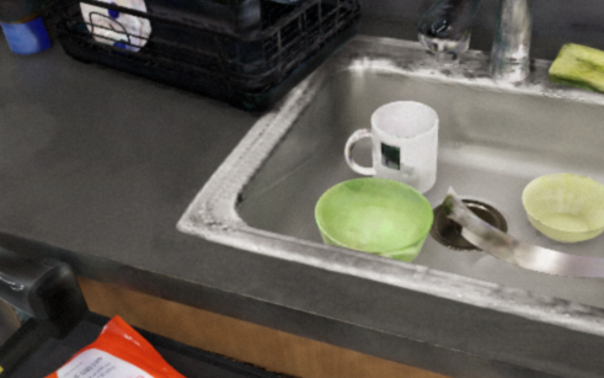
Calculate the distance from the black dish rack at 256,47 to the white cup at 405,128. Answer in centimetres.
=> Just about 23.8 cm.
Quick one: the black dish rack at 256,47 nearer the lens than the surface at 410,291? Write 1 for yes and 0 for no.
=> 0
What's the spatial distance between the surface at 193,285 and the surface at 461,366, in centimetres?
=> I get 27.0 cm.
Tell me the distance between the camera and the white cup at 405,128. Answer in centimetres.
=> About 101.7 cm from the camera.
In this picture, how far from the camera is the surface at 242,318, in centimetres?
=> I'd say 72.6 cm.
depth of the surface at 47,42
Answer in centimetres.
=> The depth is 113.4 cm.
